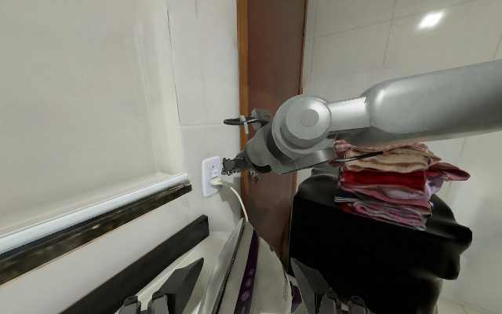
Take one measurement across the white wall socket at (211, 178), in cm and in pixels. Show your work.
Real span ≈ 12.1 cm
Opposite edges: (211, 157), (211, 194)
Apparent span = 194 − 157 = 37 px
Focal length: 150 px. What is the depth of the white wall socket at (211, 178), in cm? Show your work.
Distance = focal length × real span / apparent span = 150 × 12.1 / 37 = 49.1 cm
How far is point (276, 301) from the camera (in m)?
0.182
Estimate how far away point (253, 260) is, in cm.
17.3
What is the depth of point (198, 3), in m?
0.374
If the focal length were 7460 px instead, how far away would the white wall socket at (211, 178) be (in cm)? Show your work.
Distance = focal length × real span / apparent span = 7460 × 12.1 / 37 = 2439.6 cm
